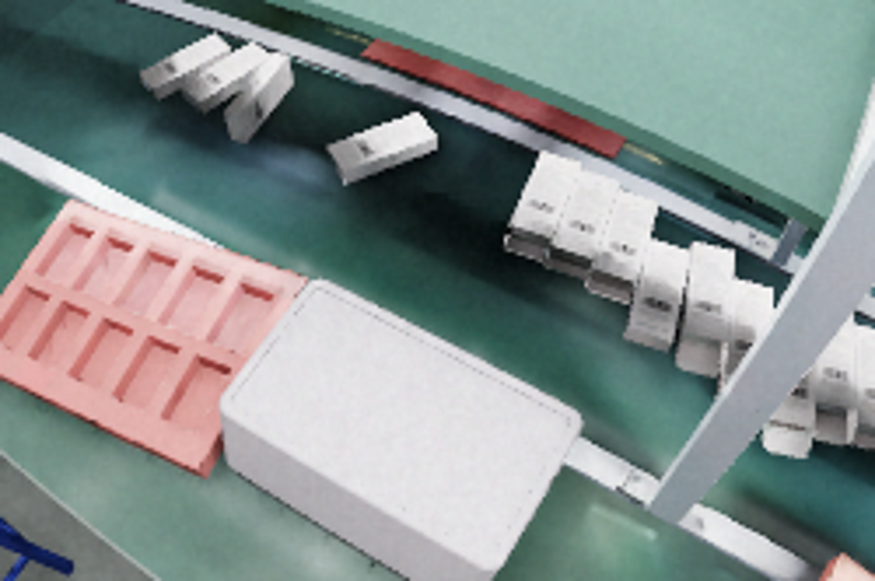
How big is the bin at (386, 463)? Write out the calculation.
Actual size ≈ 36.1 cm
Edge pixels: (253, 353), (531, 520)
Size in pixels = √((531 − 253)² + (520 − 353)²) = 324 px
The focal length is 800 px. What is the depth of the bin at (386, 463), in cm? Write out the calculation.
Distance from the camera = focal length × actual size / size in pixels = 800 × 36.1 / 324 = 89.1 cm
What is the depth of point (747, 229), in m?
1.085
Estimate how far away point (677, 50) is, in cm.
61.1
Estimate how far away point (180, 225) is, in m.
1.139
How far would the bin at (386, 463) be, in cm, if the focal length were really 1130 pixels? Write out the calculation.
Distance from the camera = focal length × actual size / size in pixels = 1130 × 36.1 / 324 = 125.9 cm
